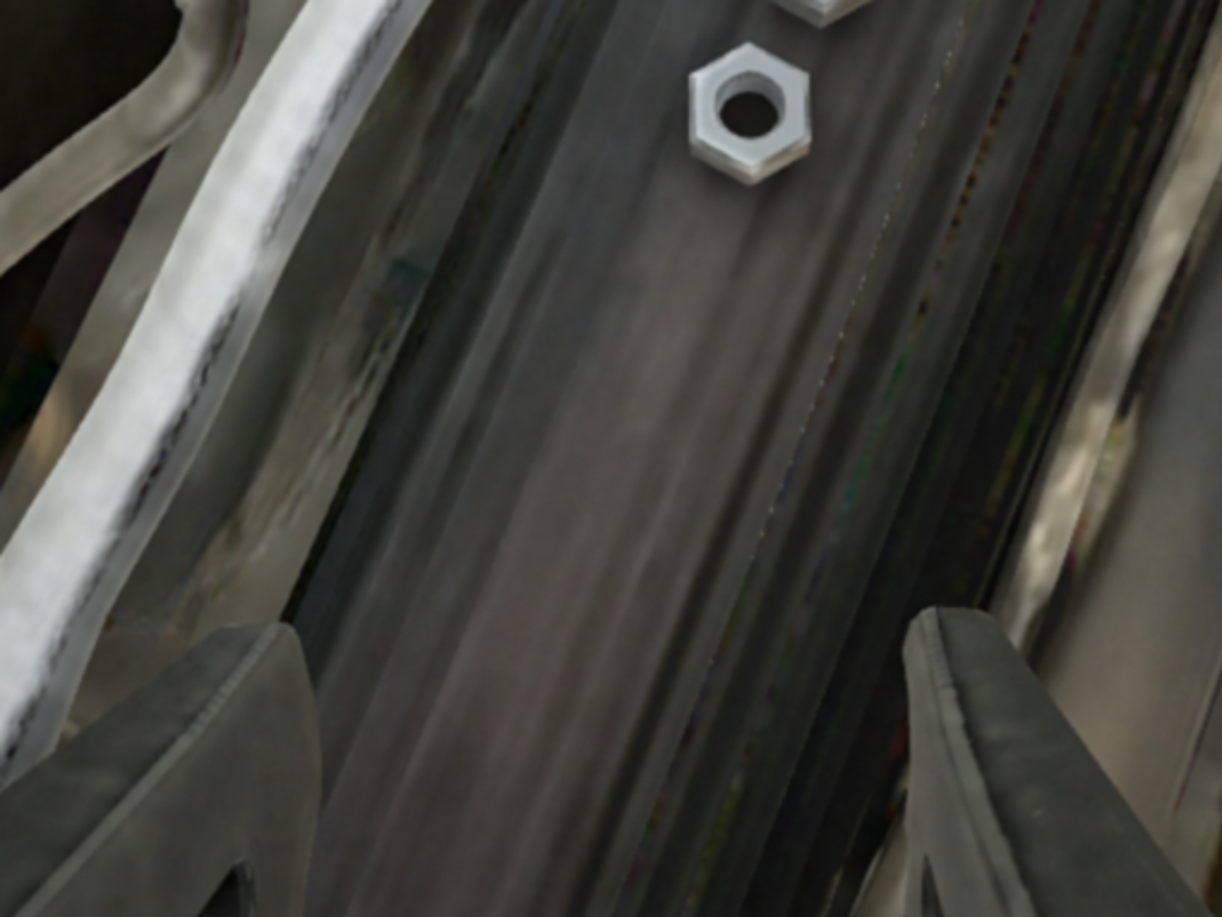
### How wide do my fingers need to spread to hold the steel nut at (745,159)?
Something like 1.7 centimeters.

